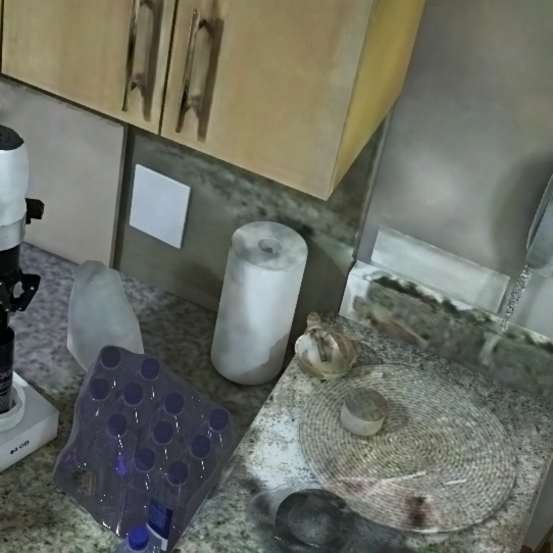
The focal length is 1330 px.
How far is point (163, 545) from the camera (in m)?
2.098
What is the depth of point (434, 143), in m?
2.234
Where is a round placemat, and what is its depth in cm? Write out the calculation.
Location: (448, 464)
Edge pixels: (314, 389), (504, 501)
Size in pixels = √((504 - 314)² + (501 - 389)²) = 221 px
Actual size ≈ 37.2 cm
Depth = focal length × actual size / size in pixels = 1330 × 37.2 / 221 = 223.9 cm
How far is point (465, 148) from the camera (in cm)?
221.6
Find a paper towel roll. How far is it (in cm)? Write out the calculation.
Location: (247, 287)
Edge pixels: (242, 383), (274, 222)
Size in pixels = √((274 - 242)² + (383 - 222)²) = 164 px
Actual size ≈ 31.0 cm
Depth = focal length × actual size / size in pixels = 1330 × 31.0 / 164 = 251.4 cm
